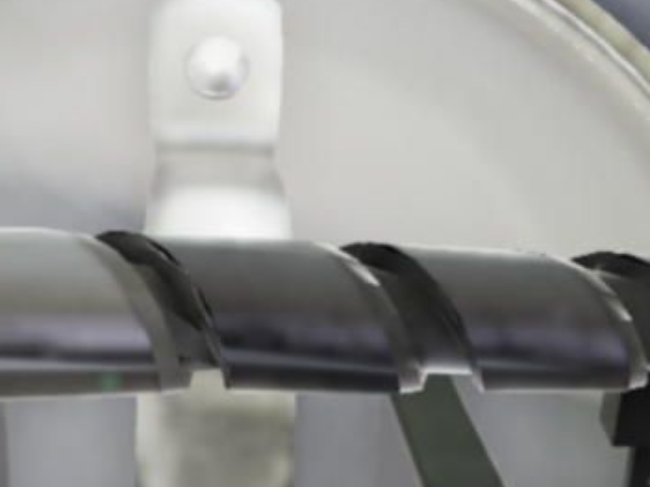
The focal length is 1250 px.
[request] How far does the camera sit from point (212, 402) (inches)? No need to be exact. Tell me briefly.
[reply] Close to 5 inches.
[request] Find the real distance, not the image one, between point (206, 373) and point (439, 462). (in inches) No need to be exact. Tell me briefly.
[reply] Roughly 1 inch in a straight line.
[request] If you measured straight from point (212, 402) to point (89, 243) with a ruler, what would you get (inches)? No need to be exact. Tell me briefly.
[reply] Estimated: 2 inches.
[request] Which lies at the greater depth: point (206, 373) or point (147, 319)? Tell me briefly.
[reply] Farther: point (206, 373)
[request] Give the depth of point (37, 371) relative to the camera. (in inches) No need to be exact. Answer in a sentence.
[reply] Its depth is about 3 inches.
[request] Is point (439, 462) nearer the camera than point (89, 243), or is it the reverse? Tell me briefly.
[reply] Going with point (89, 243).
